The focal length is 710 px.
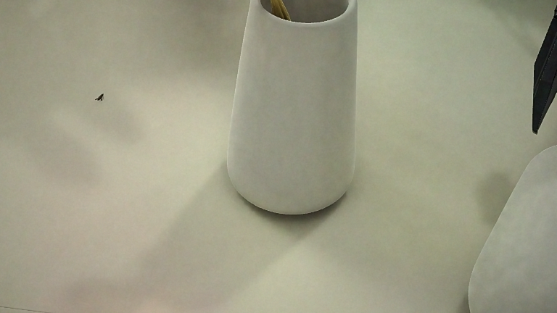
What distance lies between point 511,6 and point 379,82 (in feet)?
0.565

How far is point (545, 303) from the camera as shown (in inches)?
13.04

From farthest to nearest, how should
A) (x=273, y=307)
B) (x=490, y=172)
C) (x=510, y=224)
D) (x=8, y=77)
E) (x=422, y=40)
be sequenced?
(x=422, y=40), (x=8, y=77), (x=490, y=172), (x=273, y=307), (x=510, y=224)

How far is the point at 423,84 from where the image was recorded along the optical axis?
0.545 meters

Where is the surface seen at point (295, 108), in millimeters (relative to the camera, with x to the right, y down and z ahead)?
(9, -26, 385)

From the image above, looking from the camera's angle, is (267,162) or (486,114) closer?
(267,162)

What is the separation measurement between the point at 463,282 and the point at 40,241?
0.251m

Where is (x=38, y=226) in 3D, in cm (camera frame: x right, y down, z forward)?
(-14.5, 4.2, 43.0)

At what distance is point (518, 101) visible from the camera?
1.761ft

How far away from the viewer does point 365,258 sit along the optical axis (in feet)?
1.398

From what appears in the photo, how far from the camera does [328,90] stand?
383mm

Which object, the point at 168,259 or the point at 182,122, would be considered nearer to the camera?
the point at 168,259

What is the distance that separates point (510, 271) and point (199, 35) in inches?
12.90

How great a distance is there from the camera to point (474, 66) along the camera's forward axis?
22.23 inches

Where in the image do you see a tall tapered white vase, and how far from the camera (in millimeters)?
(281, 148), 404 millimeters

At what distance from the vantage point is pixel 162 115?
1.656ft

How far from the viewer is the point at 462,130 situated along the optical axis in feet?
1.675

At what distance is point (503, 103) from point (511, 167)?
2.66 inches
